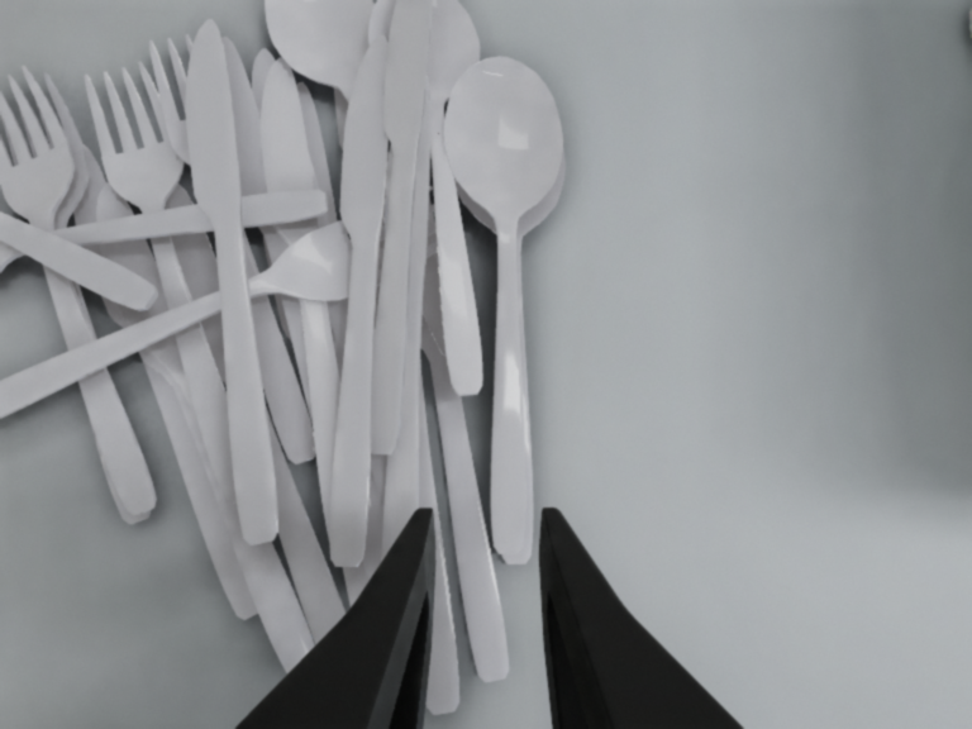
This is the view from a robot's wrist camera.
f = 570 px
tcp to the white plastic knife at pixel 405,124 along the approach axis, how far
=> 10.5 centimetres in the pointing direction.
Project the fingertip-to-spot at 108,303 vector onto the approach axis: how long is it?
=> Approx. 8.0 centimetres.
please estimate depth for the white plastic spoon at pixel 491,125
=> 18.0 centimetres.
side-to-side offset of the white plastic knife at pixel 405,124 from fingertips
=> Roughly 2.5 centimetres left for the white plastic knife at pixel 405,124.
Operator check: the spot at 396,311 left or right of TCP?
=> I'm going with left.
